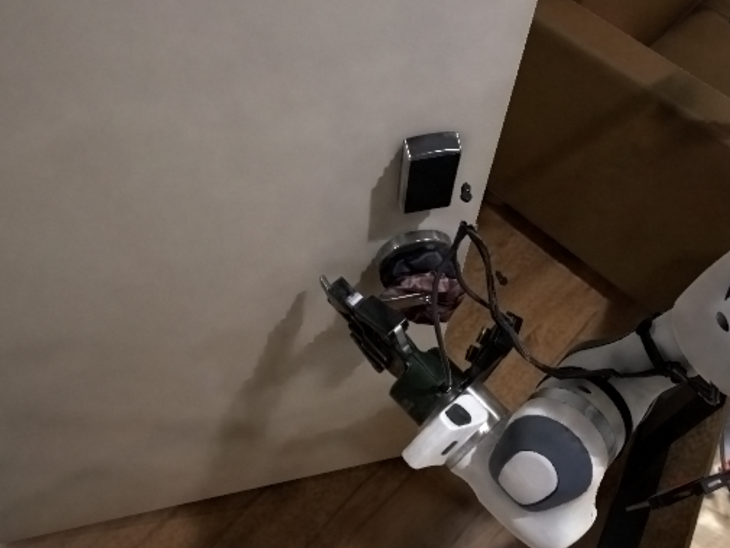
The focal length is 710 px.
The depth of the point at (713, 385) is 1.6 feet.
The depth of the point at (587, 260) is 5.9 feet.
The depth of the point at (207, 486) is 4.9 feet.
